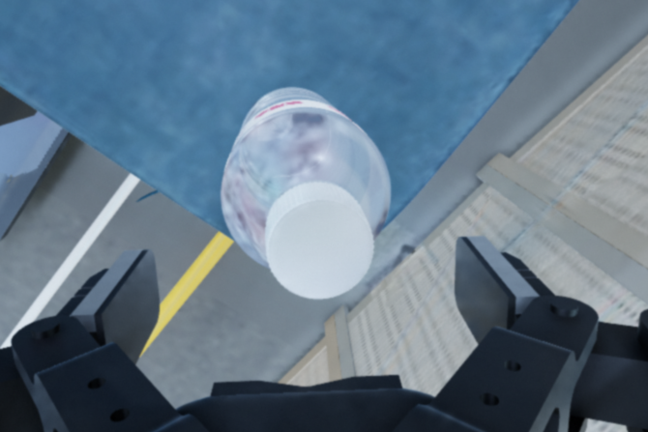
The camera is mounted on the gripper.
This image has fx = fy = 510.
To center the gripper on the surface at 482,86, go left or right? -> Easy: right.
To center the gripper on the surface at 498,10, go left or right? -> Easy: right.
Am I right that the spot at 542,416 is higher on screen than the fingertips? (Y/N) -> N.
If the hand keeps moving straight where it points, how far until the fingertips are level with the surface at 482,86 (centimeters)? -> The surface at 482,86 is 20.7 cm ahead.
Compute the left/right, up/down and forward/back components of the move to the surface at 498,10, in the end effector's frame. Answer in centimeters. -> Move the gripper 12.7 cm to the right, 8.3 cm up and 20.6 cm forward.
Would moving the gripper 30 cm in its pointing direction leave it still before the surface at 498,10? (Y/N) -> N
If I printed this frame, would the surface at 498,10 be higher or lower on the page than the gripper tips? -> The surface at 498,10 is higher in the frame.
